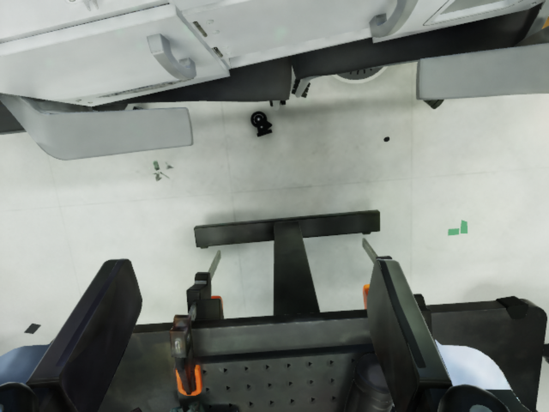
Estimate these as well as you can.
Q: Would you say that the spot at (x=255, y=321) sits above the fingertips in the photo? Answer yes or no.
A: No
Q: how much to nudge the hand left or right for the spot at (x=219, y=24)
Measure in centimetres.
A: Left by 4.7 centimetres
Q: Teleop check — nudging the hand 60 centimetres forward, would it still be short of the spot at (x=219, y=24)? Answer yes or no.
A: No
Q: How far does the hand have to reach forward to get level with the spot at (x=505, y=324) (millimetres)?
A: 167 millimetres
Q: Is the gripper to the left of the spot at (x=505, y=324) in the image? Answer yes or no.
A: Yes
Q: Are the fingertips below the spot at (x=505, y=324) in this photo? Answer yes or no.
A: No
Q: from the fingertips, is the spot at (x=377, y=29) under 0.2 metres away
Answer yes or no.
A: No
